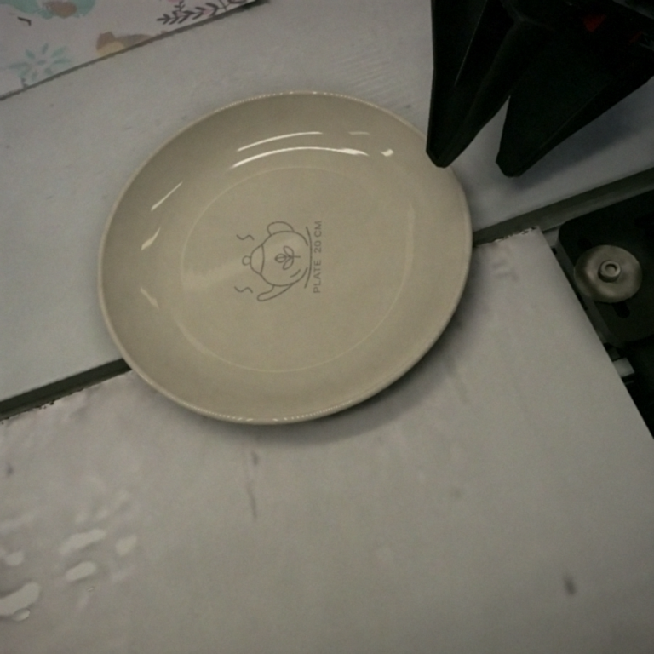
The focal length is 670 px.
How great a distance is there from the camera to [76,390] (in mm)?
377

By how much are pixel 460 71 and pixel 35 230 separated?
10.49 inches

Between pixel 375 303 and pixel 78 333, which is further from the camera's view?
pixel 78 333

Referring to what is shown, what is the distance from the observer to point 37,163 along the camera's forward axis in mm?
428

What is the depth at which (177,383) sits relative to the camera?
33.7 cm

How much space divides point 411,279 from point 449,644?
174 mm

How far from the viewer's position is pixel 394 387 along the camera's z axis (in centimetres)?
33.9

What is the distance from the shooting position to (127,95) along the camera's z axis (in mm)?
440

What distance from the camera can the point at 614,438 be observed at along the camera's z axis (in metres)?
0.32

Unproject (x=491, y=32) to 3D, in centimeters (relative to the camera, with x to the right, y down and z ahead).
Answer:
(6.9, -12.3, 28.0)

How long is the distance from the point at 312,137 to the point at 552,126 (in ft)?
0.45

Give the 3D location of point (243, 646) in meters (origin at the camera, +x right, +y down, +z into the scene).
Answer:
(-0.037, 0.144, 0.302)

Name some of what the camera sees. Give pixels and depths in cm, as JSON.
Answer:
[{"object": "beige plate", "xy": [335, 303], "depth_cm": 35.6}]

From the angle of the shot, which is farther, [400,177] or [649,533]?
[400,177]

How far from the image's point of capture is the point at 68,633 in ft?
1.03

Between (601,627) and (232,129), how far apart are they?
0.32 m

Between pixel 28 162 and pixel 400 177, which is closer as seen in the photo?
pixel 400 177

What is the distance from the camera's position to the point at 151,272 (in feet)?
1.24
